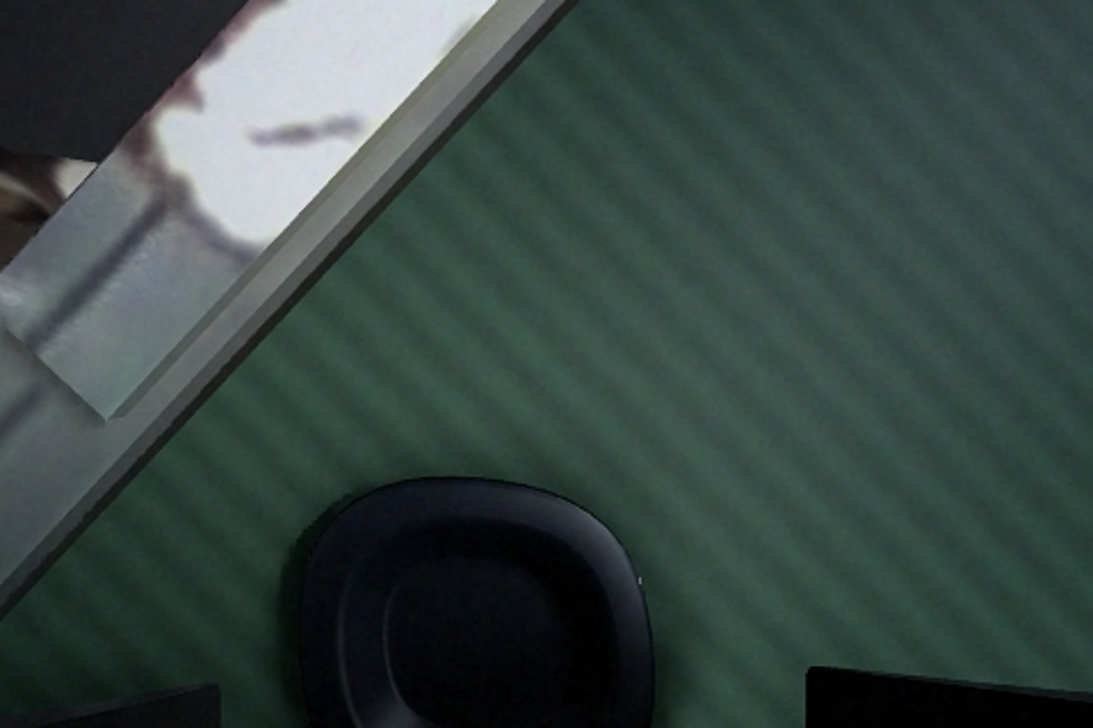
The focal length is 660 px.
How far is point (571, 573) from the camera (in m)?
0.116
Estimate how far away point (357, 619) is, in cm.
11.6
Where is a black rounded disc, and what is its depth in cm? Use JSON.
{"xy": [500, 724], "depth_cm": 12.0}
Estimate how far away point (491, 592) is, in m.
0.120
